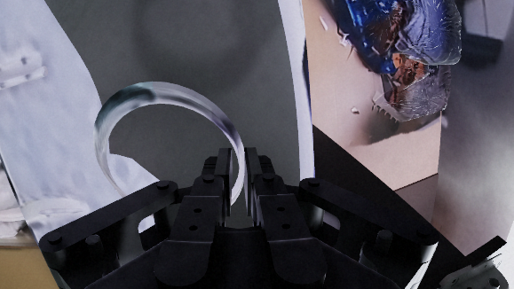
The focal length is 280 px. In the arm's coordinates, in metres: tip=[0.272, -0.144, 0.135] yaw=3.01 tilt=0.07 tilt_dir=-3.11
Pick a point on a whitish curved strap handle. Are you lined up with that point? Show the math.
Whitish curved strap handle: pixel (8, 82)
Spot straight below the gripper: (232, 138)
Gap right in the picture ≈ -0.183 m
Gap up in the picture ≈ 0.054 m
Picture right, in the arm's axes = (cos(yaw), sin(yaw)) = (cos(3.01), sin(3.01)) = (-0.991, 0.131)
Picture up, in the arm's axes = (-sin(yaw), cos(yaw)) = (-0.131, -0.991)
Move = gap right × picture right + gap up × picture up = -0.183 × (-0.991, 0.131) + 0.054 × (-0.131, -0.991) = (0.174, -0.077) m
New position = tip + move = (0.272, -0.144) + (0.174, -0.077) = (0.446, -0.221) m
Distance to move = √(0.174² + (-0.077)²) = 0.190 m
Lined up (within 0.02 m)? 0.190 ≥ 0.02, so no
